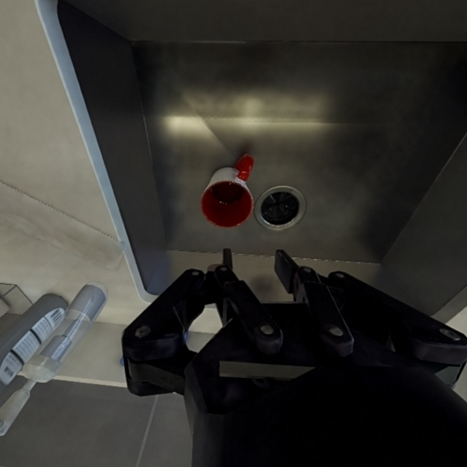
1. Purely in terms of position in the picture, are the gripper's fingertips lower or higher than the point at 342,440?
Higher
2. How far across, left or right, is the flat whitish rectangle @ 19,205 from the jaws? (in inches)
Left 12.4 inches
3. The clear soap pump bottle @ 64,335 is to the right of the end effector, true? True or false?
False
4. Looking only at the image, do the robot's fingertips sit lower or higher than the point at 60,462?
Higher
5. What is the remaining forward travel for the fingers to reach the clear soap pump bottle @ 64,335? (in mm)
70 millimetres
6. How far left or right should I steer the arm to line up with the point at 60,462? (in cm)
Left 26.2 centimetres
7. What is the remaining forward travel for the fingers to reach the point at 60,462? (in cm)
1.5 centimetres
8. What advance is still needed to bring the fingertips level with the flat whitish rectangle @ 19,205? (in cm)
10.5 centimetres
